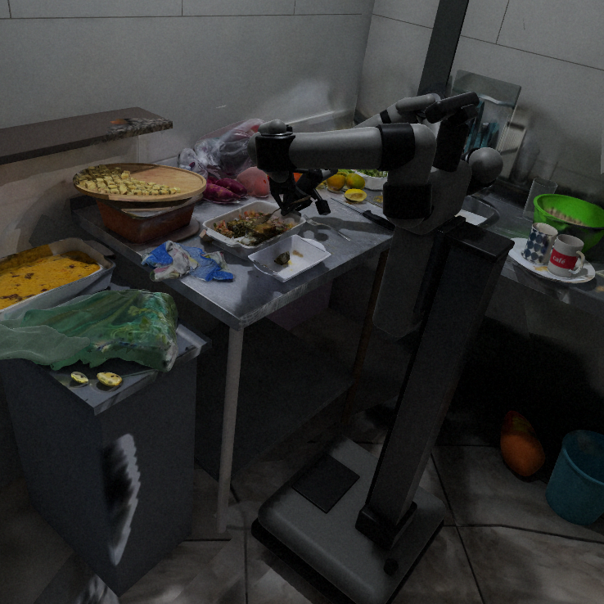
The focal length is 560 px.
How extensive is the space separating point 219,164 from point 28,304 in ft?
2.506

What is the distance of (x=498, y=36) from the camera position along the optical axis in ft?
6.691

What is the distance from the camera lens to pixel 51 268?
4.881 ft

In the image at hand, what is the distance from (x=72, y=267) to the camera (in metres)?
1.509

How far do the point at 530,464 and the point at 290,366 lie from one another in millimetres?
1030

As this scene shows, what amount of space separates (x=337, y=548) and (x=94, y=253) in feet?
3.687

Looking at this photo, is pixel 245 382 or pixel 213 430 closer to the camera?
pixel 213 430

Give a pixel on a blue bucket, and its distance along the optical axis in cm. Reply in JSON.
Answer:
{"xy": [592, 493], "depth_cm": 198.8}

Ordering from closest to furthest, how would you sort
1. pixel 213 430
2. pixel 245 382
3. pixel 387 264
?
1. pixel 387 264
2. pixel 213 430
3. pixel 245 382

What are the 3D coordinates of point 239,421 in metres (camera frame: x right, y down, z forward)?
(-0.221, 0.423, 1.965)

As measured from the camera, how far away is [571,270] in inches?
66.47

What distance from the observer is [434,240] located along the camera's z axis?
1.208 meters

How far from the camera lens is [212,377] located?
2133mm

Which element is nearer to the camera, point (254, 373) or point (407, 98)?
point (407, 98)

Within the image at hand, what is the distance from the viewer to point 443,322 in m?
1.284

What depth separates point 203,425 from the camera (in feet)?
6.325

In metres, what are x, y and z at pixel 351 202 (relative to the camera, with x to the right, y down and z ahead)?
(0.173, -0.346, 1.939)

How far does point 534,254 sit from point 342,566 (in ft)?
3.680
